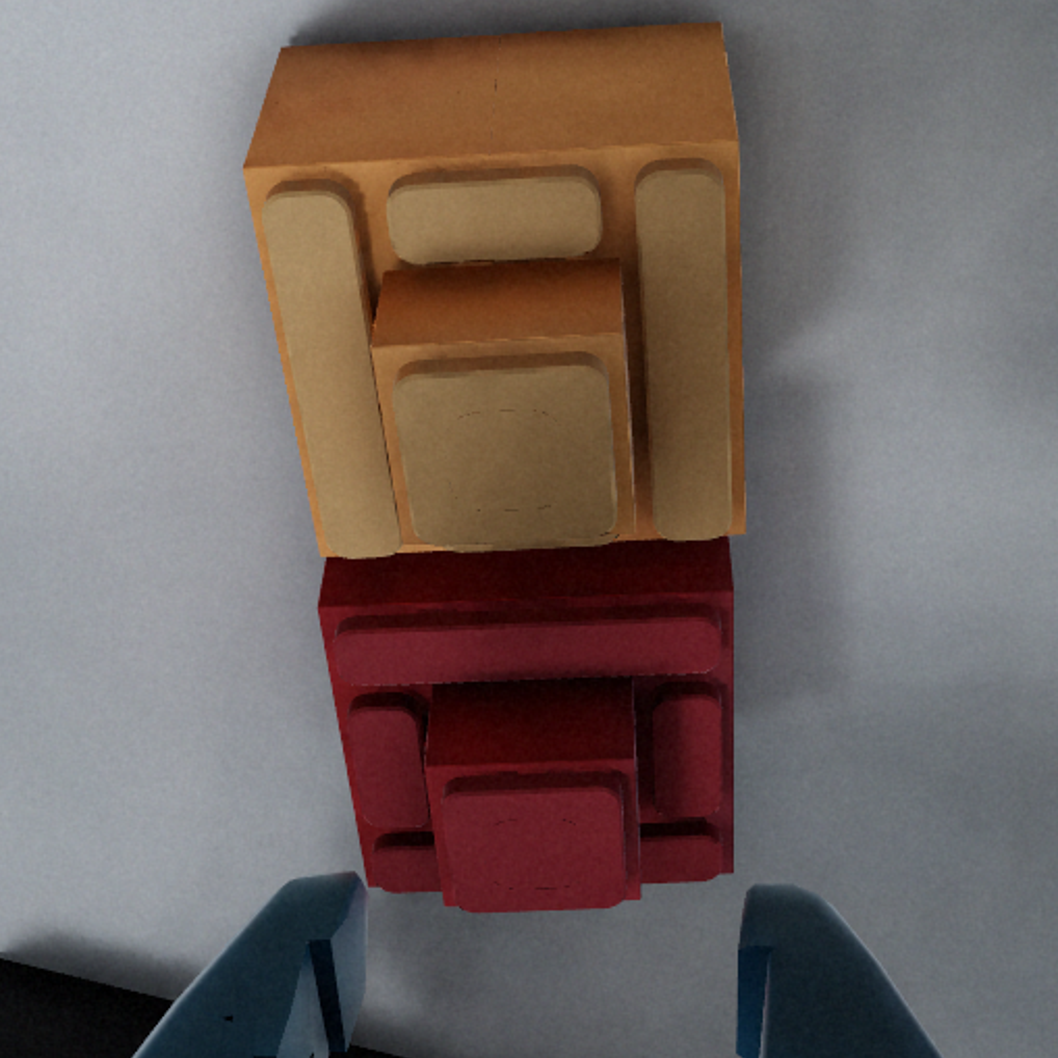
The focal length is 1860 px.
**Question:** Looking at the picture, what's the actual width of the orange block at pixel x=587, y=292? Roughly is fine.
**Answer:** 3 centimetres wide.

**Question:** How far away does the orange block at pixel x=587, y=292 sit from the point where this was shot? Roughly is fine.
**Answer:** The orange block at pixel x=587, y=292 sits about 12 centimetres away.

